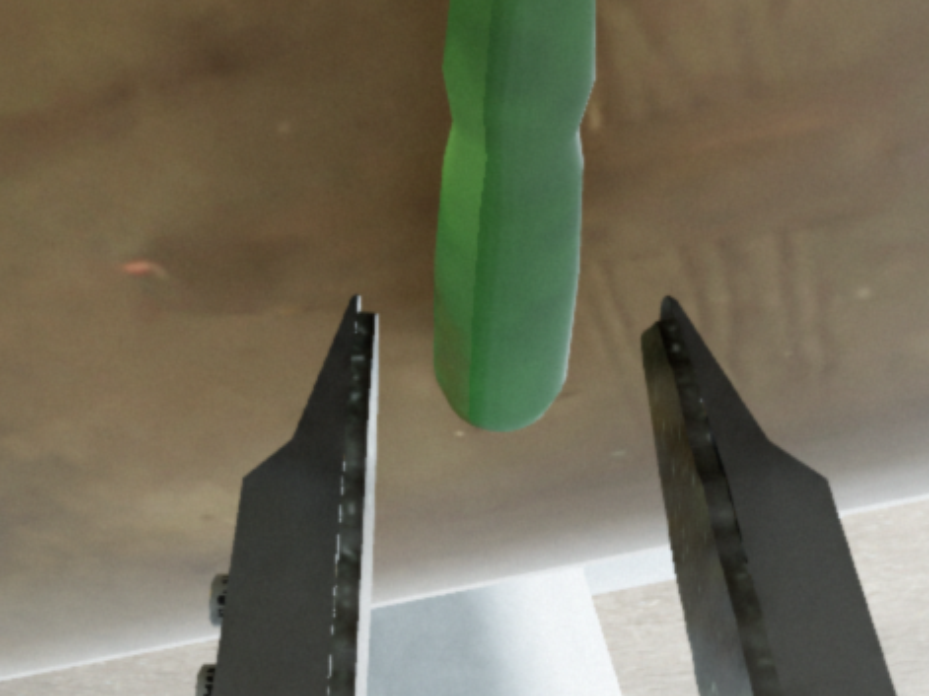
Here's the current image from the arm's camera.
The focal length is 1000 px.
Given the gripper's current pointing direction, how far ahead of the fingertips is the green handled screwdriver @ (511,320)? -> around 0.9 centimetres
